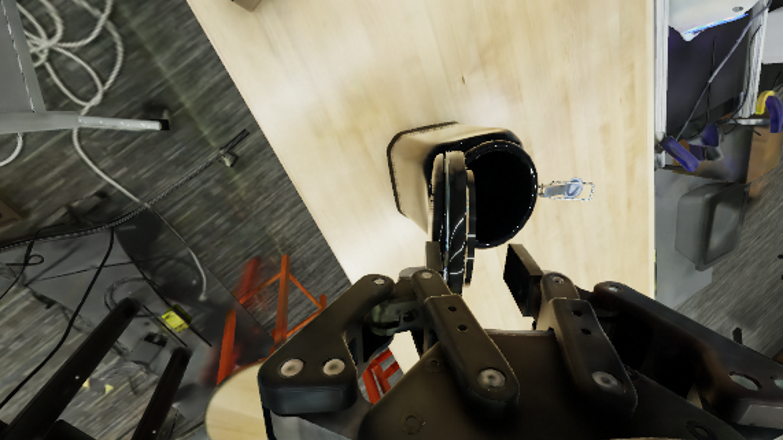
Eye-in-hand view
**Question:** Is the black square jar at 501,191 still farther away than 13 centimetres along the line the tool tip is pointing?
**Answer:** Yes

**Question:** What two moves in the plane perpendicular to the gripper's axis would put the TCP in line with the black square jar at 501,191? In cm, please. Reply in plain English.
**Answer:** To line the gripper up with the black square jar at 501,191 in its own frame, it should move 7.4 centimetres right and 1.2 centimetres down.

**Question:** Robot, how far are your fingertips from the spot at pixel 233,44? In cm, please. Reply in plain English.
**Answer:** The separation between the fingertips and the spot at pixel 233,44 measures 33.0 centimetres.

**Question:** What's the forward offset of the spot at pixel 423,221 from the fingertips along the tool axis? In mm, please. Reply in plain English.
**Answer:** The fingertips would draw even with the spot at pixel 423,221 after a forward move of 172 millimetres.

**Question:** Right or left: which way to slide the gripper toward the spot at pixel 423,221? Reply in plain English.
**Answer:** Compared with the jaws, the spot at pixel 423,221 is off to the left.

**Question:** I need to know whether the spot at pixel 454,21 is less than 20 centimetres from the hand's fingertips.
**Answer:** No

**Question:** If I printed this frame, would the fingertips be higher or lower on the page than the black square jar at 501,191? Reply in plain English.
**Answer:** The fingertips are lower in the frame.

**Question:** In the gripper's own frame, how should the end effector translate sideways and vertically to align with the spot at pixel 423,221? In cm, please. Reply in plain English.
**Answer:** The alignment correction needed for the spot at pixel 423,221 in the gripper frame is 2.2 centimetres left and 3.5 centimetres down.

